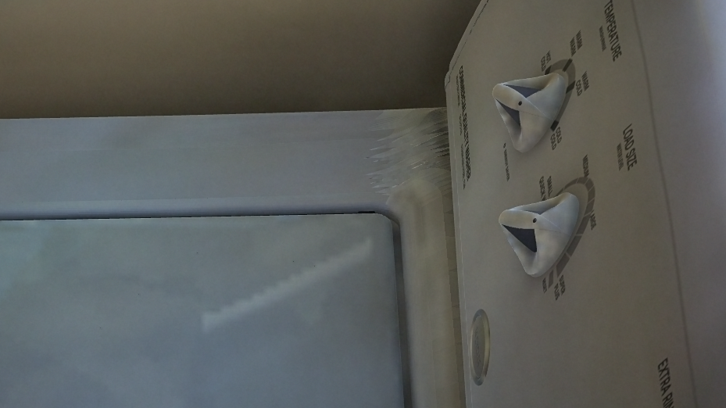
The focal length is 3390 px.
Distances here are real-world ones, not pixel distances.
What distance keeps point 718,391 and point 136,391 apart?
13.65 inches

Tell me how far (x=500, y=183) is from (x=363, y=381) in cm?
10.6

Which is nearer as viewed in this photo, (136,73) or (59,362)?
(59,362)

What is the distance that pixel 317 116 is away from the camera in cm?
166.8

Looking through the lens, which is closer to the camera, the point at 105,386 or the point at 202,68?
the point at 105,386

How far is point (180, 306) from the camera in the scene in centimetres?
153.1

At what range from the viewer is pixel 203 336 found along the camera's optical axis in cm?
151.0

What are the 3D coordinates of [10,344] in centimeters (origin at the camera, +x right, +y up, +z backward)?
(-15.6, -6.2, -150.5)

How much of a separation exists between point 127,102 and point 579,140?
0.377 meters

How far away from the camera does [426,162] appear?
5.314 ft

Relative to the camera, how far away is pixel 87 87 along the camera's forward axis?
173.4 cm

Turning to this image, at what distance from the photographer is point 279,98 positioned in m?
1.738

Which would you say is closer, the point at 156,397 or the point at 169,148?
the point at 156,397

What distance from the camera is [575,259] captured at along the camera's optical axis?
1.370 m

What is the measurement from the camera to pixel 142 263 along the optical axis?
5.129ft

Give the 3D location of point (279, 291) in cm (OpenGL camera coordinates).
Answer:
(-3.8, -4.0, -154.3)

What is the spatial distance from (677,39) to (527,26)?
0.159 metres

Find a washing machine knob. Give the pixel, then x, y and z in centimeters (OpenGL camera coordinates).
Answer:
[543, 240], at (7.4, -1.5, -138.6)
